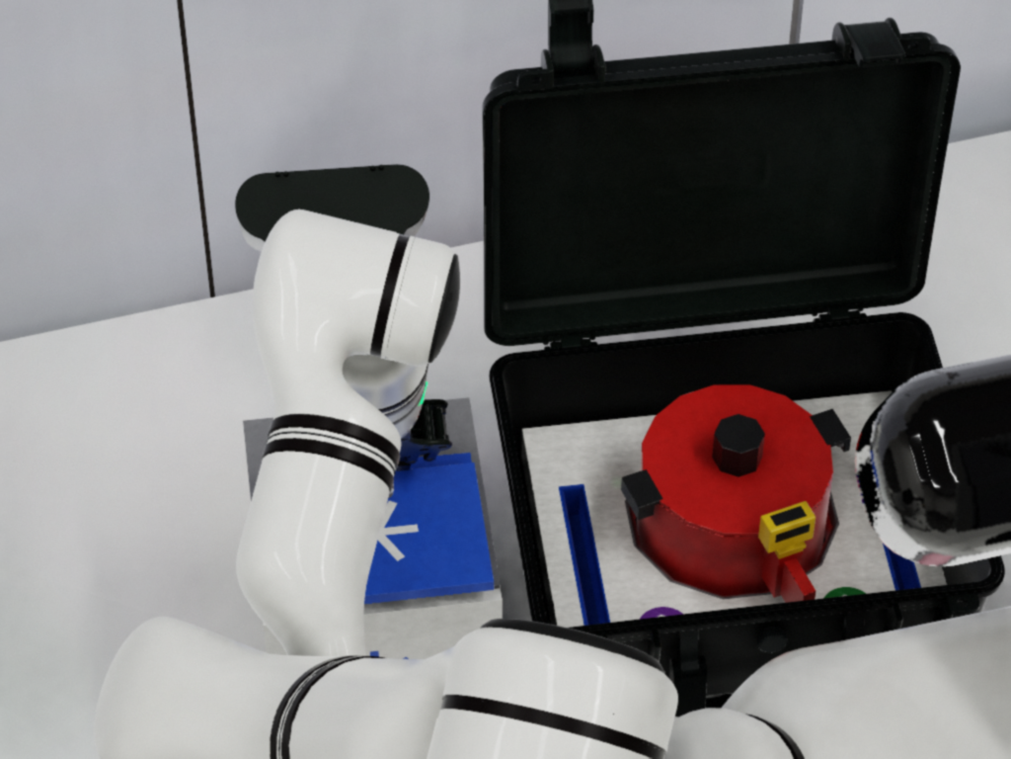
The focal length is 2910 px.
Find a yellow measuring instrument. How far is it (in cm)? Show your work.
Location: (800, 529)
Edge pixels: (758, 536), (815, 517)
Apparent size = sqrt((815 - 758)^2 + (536 - 517)^2) = 60 px
Real size: about 3.7 cm
Depth = focal length * real size / apparent size = 2910 * 3.7 / 60 = 179.4 cm
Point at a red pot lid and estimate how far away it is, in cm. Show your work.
Location: (755, 459)
Edge pixels: (642, 442), (831, 478)
Apparent size = sqrt((831 - 642)^2 + (478 - 442)^2) = 192 px
Real size: about 11.5 cm
Depth = focal length * real size / apparent size = 2910 * 11.5 / 192 = 174.3 cm
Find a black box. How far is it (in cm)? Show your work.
Location: (703, 182)
Edge pixels: (483, 307), (932, 333)
Apparent size = sqrt((932 - 483)^2 + (333 - 307)^2) = 450 px
Real size: about 28.2 cm
Depth = focal length * real size / apparent size = 2910 * 28.2 / 450 = 182.4 cm
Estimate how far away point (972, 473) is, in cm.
102.7
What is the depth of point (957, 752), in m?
1.081
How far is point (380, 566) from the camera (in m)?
1.594
